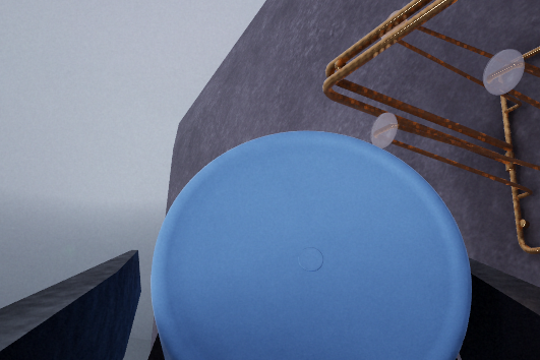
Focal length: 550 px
You're looking through the wrist camera. How would you move to aim straight at the gold wire cup rack near (503, 66) (mm)?
right: 94, then up: 31
Compute the distance along the gripper's forward axis from the finger tips to the gold wire cup rack near (503, 66). (Unit: mm) Digits only.
128
